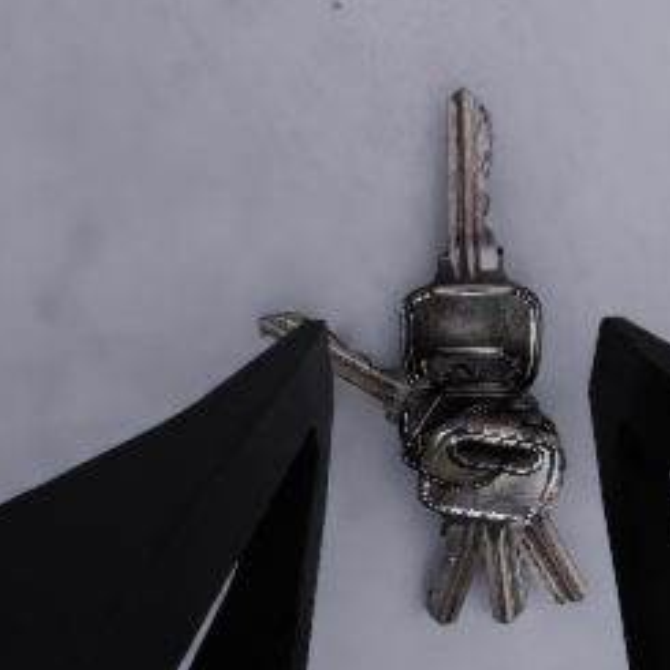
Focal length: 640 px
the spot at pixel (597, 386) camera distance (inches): 3.3
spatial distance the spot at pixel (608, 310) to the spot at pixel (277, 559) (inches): 2.8
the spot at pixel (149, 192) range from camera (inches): 4.4
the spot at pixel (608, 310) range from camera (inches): 4.2
